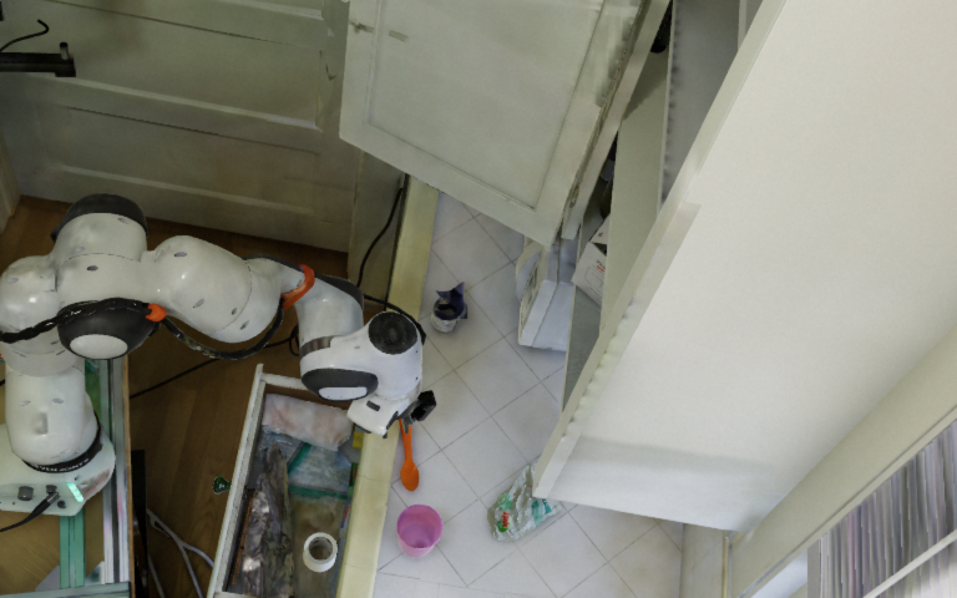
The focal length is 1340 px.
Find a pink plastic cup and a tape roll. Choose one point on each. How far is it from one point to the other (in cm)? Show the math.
Pink plastic cup: at (421, 531), depth ≈ 224.8 cm
Tape roll: at (323, 564), depth ≈ 235.2 cm
Gap across the image ≈ 19.3 cm
Depth gap = 235.2 − 224.8 = 10.4 cm
Distance = √(gap across the image² + depth gap²) = √(19.3² + 10.4²) = 21.9 cm
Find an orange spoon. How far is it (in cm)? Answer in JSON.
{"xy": [410, 476], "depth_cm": 228.9}
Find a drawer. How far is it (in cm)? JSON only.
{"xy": [228, 536], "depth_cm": 231.5}
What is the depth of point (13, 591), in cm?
217.2
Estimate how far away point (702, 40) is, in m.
1.60
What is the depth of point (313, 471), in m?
2.47
